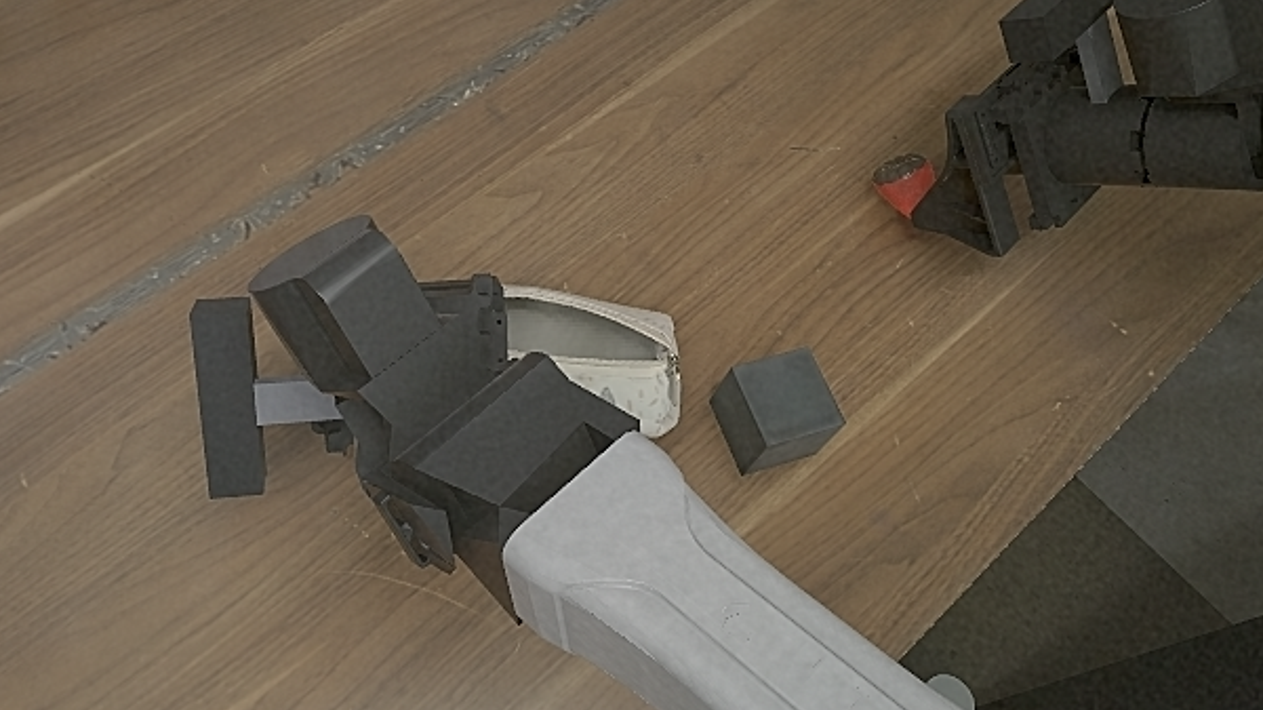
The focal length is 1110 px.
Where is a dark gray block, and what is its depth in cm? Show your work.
Position in the image: (773, 392)
Opposite edges: (722, 432), (829, 386)
Size in the image = sqrt((829 - 722)^2 + (432 - 386)^2) = 116 px
Real size: about 7.1 cm
Depth = focal length * real size / size in the image = 1110 * 7.1 / 116 = 67.9 cm
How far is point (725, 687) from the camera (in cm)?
31.6
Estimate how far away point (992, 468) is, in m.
0.703
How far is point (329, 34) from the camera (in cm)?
82.0
